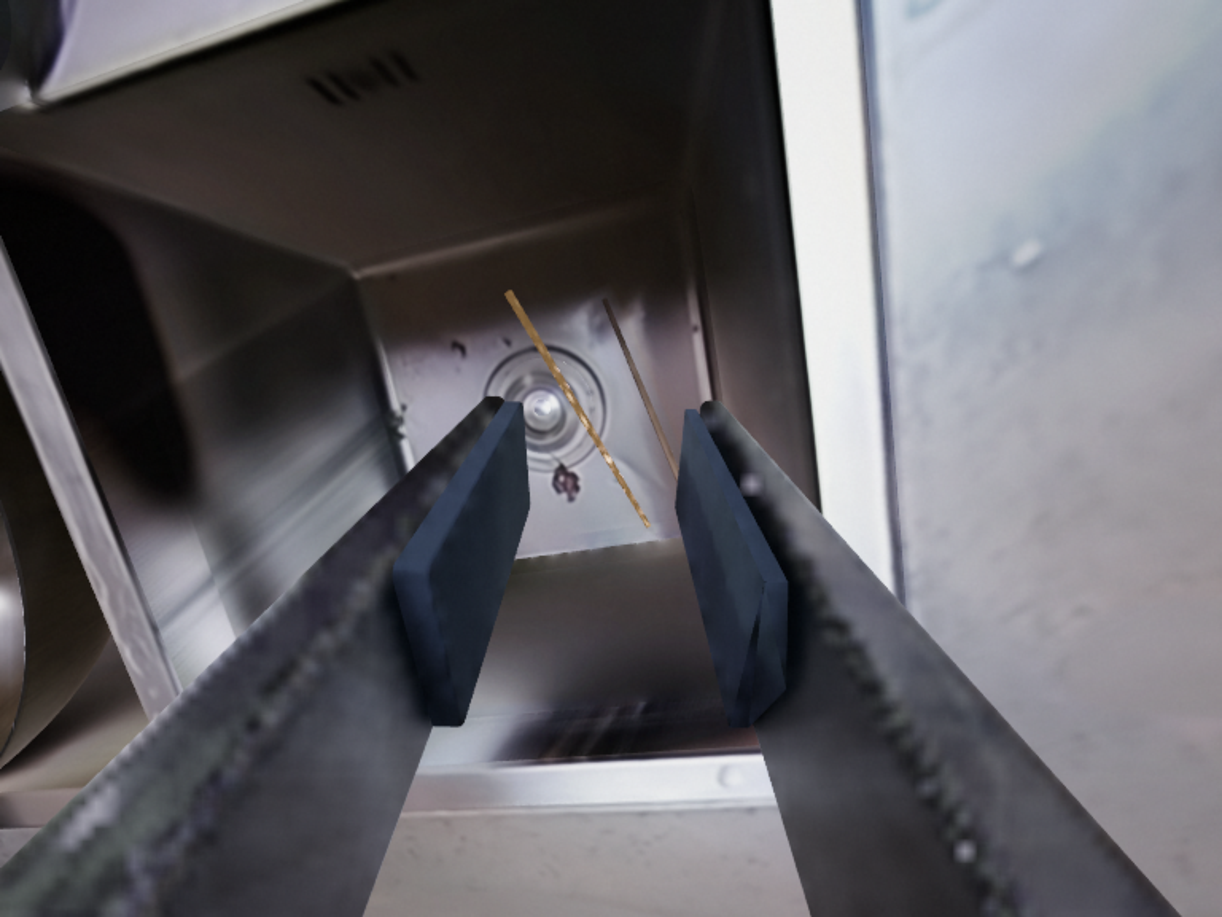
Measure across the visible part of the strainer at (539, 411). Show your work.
Physical size ~ 8.3 cm
Edge pixels: (513, 368), (563, 450)
Size in pixels = sqrt((563 - 513)**2 + (450 - 368)**2) = 96 px
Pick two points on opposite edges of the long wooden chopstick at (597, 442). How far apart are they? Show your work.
Physical size ~ 23.2 cm
Edge pixels: (507, 291), (648, 526)
Size in pixels = sqrt((648 - 507)**2 + (526 - 291)**2) = 274 px
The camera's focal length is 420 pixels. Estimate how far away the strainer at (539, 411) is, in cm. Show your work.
Distance from the camera = focal length * physical size / size in pixels = 420 * 8.3 / 96 = 36.3 cm
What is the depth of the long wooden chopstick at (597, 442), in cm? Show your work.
Distance from the camera = focal length * physical size / size in pixels = 420 * 23.2 / 274 = 35.6 cm
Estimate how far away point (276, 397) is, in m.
0.284
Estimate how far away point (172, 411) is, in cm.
22.5
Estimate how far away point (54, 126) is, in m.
0.176
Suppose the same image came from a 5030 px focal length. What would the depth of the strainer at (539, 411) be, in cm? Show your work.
Distance from the camera = focal length * physical size / size in pixels = 5030 * 8.3 / 96 = 434.9 cm
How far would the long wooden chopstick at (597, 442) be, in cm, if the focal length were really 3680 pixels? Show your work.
Distance from the camera = focal length * physical size / size in pixels = 3680 * 23.2 / 274 = 311.6 cm
